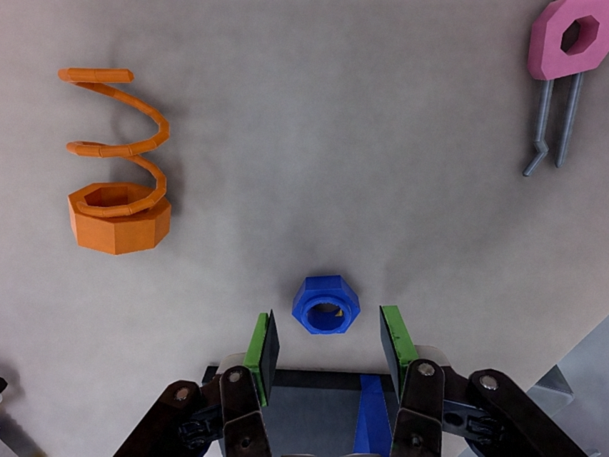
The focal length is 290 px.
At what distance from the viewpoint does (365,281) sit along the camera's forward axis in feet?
0.546

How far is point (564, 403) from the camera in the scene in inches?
37.32

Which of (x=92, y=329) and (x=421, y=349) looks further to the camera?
(x=92, y=329)

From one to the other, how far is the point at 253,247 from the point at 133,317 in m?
0.104

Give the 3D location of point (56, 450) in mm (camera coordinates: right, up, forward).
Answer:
(-253, -226, 286)

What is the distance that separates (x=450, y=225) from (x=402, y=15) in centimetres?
9.5

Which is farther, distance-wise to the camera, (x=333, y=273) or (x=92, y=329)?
(x=92, y=329)

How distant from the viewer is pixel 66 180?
0.144 m

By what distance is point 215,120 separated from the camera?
5.00 inches

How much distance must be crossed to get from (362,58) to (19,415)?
15.73 inches

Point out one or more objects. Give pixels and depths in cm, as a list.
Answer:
- orange coil spring ring (138, 216): 12.0 cm
- nut (312, 288): 15.7 cm
- pink ring-headed pronged clip (555, 21): 9.9 cm

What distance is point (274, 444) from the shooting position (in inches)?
9.08

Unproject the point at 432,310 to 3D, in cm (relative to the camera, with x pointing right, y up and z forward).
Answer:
(7.6, -4.9, 17.5)

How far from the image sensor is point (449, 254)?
0.155 meters

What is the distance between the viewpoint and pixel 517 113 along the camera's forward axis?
12.1 cm

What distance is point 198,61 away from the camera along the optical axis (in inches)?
4.58

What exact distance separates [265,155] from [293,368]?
15.4 cm

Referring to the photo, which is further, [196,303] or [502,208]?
[196,303]
